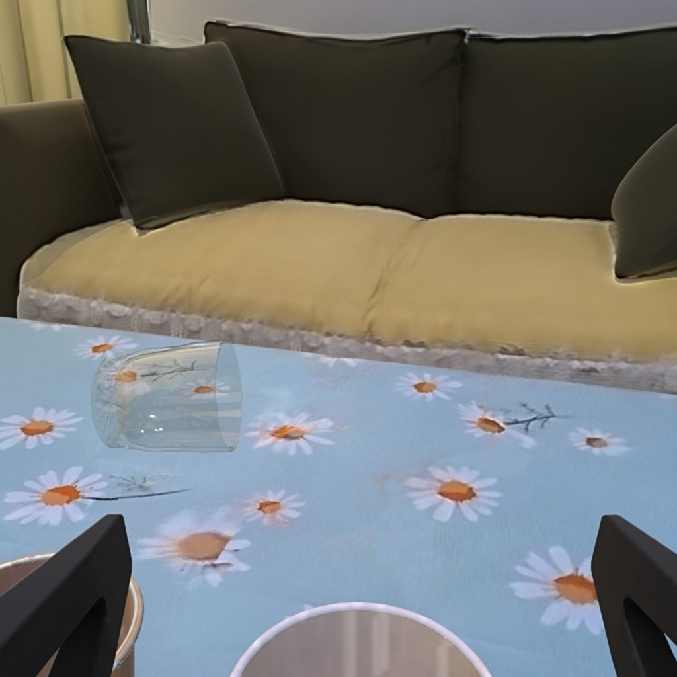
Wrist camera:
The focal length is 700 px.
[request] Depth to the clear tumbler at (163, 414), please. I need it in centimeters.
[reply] about 46.2cm
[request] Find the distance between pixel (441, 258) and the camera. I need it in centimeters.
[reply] about 107.6cm
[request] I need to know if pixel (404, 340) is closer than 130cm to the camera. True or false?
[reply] true
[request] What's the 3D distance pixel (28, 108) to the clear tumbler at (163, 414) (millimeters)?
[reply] about 899mm
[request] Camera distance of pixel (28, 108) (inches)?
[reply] about 45.3in
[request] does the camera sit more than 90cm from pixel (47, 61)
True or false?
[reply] true
